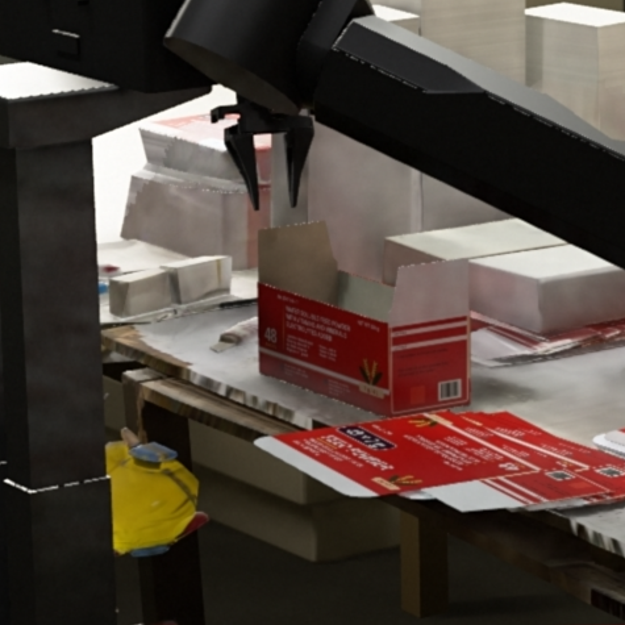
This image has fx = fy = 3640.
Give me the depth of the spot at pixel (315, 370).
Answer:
About 3.45 metres from the camera.
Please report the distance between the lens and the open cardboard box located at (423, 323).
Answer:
It's 3.35 metres away.
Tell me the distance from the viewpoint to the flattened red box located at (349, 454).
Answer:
Its depth is about 3.21 metres.
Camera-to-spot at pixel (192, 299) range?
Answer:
It's about 3.83 metres away.
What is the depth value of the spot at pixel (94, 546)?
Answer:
Maybe 3.00 metres.
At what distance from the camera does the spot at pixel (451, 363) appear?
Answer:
Its depth is about 3.38 metres.
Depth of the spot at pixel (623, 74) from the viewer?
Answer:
3.84 metres or so.
